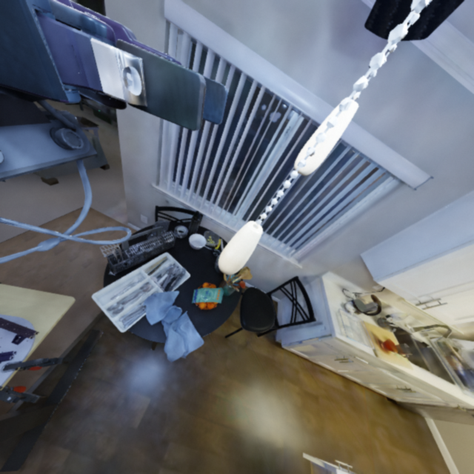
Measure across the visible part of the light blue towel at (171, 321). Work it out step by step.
Actual span: about 42.1 cm
Edges: (157, 293), (187, 354)
Span in pixels = sqrt((187 - 157)^2 + (354 - 293)^2) = 68 px
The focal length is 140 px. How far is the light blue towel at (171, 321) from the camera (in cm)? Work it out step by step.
Depth = focal length * actual span / span in pixels = 140 * 42.1 / 68 = 86.7 cm
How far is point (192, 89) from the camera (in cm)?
6.5
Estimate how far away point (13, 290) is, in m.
0.651
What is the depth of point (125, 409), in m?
1.085
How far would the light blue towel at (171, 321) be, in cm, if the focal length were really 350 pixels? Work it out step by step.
Depth = focal length * actual span / span in pixels = 350 * 42.1 / 68 = 216.7 cm
